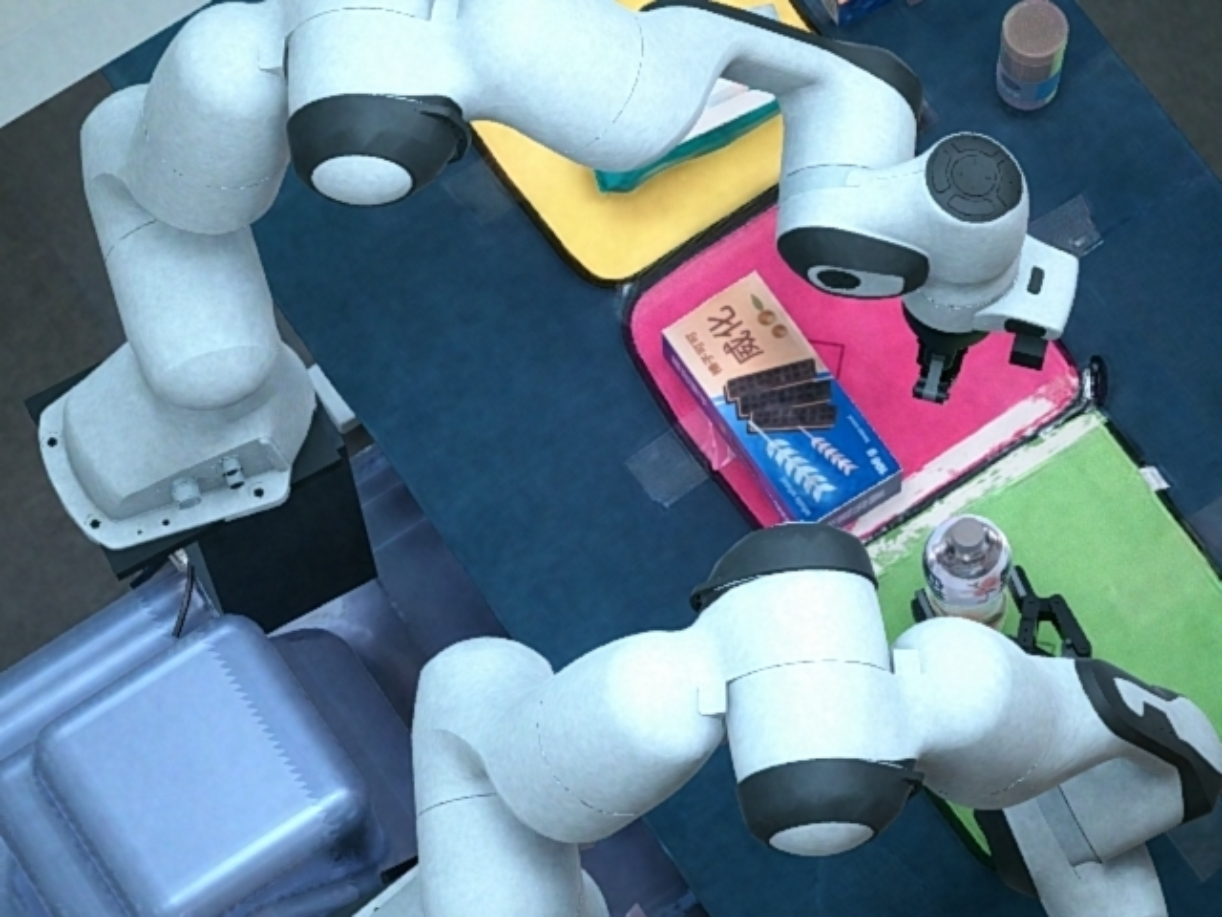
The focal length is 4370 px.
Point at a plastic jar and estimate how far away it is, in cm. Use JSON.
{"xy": [1020, 86], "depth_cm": 357.7}
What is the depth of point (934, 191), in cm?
307.1
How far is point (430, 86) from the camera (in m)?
2.910
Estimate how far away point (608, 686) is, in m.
2.818
